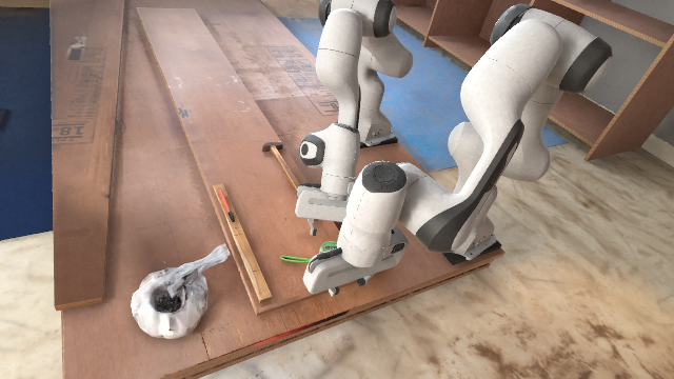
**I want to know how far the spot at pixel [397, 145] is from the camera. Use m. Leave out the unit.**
1.63

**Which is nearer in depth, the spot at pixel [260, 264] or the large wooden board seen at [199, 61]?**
spot at pixel [260, 264]

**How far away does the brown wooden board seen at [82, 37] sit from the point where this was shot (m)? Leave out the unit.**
1.81

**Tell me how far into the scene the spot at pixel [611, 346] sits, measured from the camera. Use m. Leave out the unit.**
1.17

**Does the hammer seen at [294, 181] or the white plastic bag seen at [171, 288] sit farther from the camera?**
hammer

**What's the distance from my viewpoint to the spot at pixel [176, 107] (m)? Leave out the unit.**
1.48

